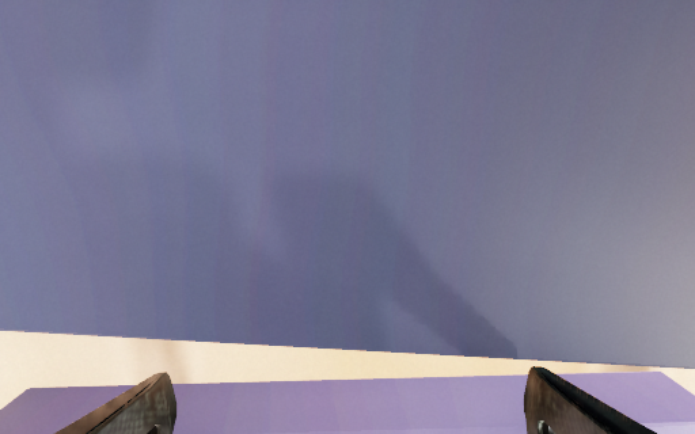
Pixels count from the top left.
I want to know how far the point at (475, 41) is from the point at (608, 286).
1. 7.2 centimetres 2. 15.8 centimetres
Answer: 1. 7.2 centimetres
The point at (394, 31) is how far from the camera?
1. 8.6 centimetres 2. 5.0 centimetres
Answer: 1. 8.6 centimetres
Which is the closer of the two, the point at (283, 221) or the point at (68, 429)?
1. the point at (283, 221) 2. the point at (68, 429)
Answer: 2. the point at (68, 429)
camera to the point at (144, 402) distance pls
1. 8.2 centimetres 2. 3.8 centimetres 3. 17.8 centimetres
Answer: 1. 8.2 centimetres
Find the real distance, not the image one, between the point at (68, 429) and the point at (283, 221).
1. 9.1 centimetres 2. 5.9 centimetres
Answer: 2. 5.9 centimetres
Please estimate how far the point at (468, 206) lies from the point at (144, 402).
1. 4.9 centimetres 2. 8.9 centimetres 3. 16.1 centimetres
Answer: 2. 8.9 centimetres
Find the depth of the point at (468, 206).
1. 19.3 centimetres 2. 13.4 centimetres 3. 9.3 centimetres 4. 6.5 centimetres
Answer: 3. 9.3 centimetres
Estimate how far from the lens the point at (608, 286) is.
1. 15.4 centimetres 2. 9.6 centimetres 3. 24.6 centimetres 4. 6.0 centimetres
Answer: 2. 9.6 centimetres
